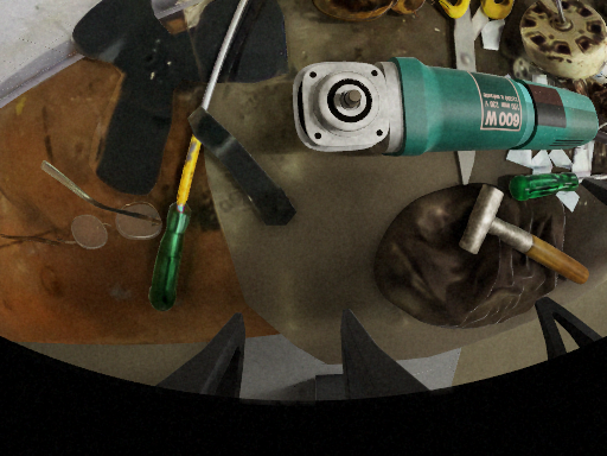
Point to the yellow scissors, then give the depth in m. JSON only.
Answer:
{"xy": [470, 26], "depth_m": 0.233}

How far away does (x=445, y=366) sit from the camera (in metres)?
0.580

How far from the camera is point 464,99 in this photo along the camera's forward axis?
18.9 centimetres

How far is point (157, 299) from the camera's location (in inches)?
10.90

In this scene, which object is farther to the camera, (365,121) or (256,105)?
(256,105)

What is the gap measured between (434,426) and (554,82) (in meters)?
0.400

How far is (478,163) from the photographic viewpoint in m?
0.272

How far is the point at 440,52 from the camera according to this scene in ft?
0.812

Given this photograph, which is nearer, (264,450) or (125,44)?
(264,450)

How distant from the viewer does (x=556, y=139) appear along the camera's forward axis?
204 mm

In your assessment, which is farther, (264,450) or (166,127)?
(166,127)

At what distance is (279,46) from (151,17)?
14.1 cm

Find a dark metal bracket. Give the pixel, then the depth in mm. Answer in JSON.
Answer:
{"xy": [216, 140], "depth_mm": 250}

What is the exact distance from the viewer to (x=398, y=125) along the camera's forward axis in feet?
0.638

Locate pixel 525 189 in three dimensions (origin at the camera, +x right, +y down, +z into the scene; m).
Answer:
(0.216, -0.038, 0.249)

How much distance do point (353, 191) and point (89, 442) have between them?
27.6 centimetres

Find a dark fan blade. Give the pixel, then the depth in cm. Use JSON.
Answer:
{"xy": [119, 140], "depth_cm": 26.1}

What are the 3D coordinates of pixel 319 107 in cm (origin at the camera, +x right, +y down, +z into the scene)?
(1.0, -7.3, 18.1)

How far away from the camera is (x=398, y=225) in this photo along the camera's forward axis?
280 millimetres

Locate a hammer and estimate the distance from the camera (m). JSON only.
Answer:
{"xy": [480, 222], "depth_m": 0.245}

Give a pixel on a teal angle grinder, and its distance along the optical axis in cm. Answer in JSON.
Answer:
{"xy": [473, 121], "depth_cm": 19.4}

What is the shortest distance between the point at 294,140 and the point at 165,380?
9.03 inches
